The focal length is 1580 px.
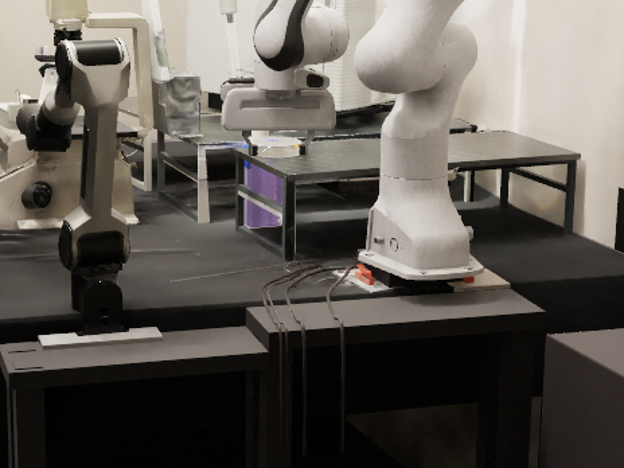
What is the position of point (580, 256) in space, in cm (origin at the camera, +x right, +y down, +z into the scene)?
(47.5, 3.9, 278.7)

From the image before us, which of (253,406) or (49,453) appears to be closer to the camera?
(253,406)

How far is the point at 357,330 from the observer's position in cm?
237.9

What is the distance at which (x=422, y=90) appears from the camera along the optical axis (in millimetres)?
2561

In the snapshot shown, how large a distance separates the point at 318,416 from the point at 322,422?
1.489m

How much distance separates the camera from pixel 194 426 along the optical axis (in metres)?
2.484

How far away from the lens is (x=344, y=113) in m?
3.113

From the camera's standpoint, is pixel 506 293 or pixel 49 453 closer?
pixel 506 293

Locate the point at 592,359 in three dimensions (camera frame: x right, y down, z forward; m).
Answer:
(0.416, 0.187, 2.333)

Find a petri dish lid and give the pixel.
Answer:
(261,144)

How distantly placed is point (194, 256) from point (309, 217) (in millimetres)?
369

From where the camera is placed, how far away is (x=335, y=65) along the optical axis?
3070 mm

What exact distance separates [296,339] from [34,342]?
1.289ft

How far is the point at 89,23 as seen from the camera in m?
2.889

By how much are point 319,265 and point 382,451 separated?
1.282m

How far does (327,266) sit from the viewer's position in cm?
268.7

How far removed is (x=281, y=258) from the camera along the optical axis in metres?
2.733

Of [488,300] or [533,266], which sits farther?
[533,266]
